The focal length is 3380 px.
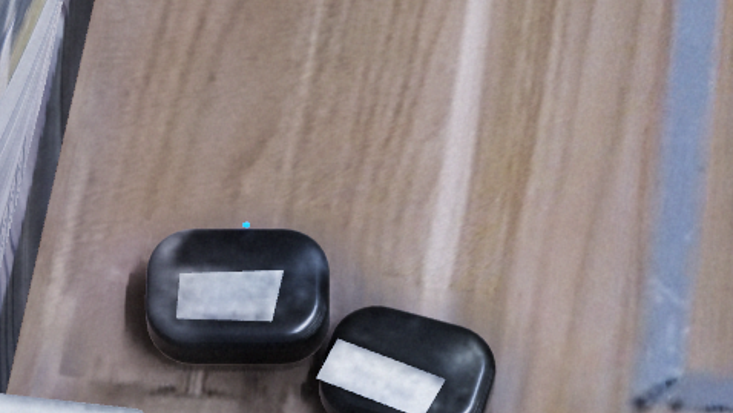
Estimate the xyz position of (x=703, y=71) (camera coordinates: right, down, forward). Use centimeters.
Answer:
(14.9, -6.0, 149.7)

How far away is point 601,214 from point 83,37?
322mm

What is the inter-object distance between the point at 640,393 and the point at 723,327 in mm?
48

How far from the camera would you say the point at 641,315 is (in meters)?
1.44

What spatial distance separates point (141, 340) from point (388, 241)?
115 millimetres

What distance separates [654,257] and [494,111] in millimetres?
99

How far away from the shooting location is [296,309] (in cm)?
140.7

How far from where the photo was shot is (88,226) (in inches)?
57.38

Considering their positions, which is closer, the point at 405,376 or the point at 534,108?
the point at 405,376

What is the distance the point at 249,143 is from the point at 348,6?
8.3cm

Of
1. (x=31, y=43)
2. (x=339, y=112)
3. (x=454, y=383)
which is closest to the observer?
(x=31, y=43)

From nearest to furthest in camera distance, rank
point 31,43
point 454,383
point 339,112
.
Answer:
point 31,43 < point 454,383 < point 339,112

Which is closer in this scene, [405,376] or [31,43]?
[31,43]

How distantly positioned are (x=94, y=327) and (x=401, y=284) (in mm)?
132

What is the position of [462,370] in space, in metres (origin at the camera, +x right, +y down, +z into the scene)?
(0.040, 0.068, 1.397)

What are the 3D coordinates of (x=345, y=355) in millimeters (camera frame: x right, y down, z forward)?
(-9, 62, 1400)

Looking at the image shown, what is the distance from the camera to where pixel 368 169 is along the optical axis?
1.47m

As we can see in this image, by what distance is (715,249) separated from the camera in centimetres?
145.2

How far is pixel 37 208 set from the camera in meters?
1.58

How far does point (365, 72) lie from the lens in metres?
1.50

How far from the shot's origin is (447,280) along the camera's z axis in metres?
1.44

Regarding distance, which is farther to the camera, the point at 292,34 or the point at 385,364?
the point at 292,34

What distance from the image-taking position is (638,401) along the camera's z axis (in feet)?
4.64
